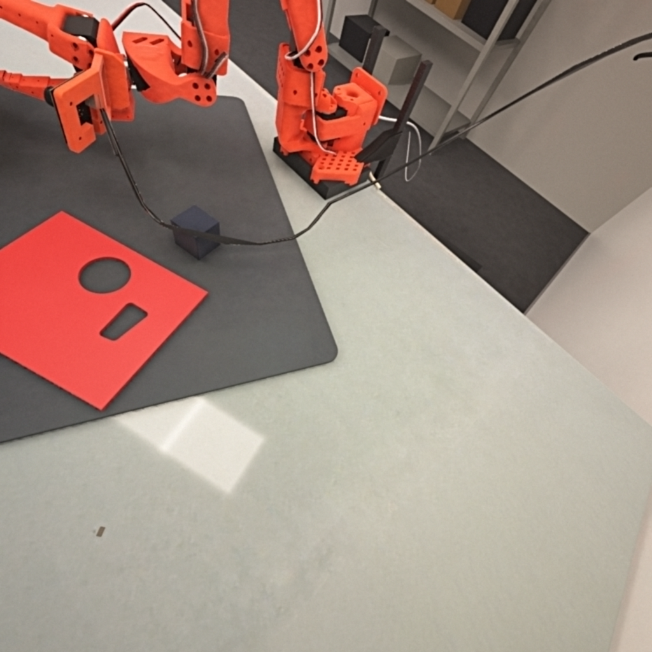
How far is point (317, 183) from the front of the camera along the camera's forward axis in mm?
382

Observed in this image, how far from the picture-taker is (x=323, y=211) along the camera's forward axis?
0.973 ft

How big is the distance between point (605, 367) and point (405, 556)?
0.569m

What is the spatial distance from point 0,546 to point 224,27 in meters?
0.380

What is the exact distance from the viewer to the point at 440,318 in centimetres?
34.4

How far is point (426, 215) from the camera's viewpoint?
1659 mm

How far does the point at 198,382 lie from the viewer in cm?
24.8

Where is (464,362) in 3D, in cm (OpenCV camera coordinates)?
(13.8, 3.7, 32.4)

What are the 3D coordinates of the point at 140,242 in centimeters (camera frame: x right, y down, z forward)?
(-16.9, -7.6, 29.5)

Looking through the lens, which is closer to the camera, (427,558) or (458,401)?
(427,558)

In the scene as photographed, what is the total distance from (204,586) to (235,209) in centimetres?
31.9

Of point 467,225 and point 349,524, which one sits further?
point 467,225

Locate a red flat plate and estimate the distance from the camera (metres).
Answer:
[37, 312], 0.241 metres

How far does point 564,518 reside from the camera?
10.66 inches

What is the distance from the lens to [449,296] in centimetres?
36.3

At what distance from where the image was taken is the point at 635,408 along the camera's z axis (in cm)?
43.3

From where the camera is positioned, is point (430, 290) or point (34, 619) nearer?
point (34, 619)

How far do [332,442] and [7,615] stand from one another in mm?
201
